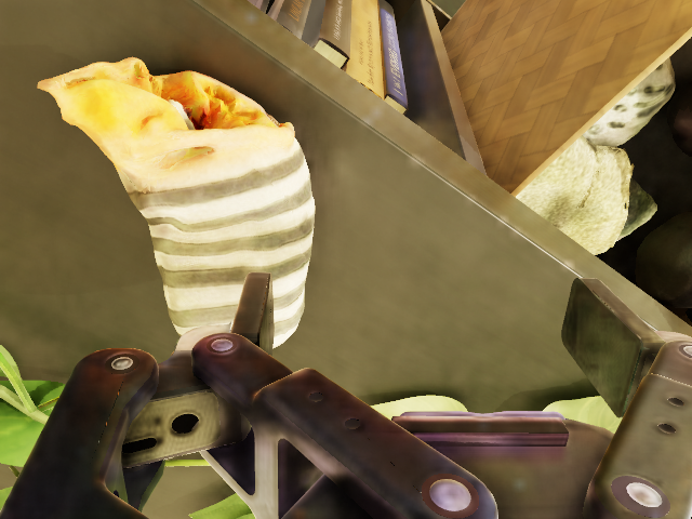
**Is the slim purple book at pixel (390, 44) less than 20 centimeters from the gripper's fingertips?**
nope

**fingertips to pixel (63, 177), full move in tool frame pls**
13.7 centimeters to the left, then 1.6 centimeters up, then 7.6 centimeters forward

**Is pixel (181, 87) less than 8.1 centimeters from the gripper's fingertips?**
nope

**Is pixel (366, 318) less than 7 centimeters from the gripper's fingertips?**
nope

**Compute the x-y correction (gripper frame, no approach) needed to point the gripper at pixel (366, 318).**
0.8 centimeters to the left, then 6.0 centimeters down

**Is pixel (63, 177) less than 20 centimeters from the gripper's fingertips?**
yep

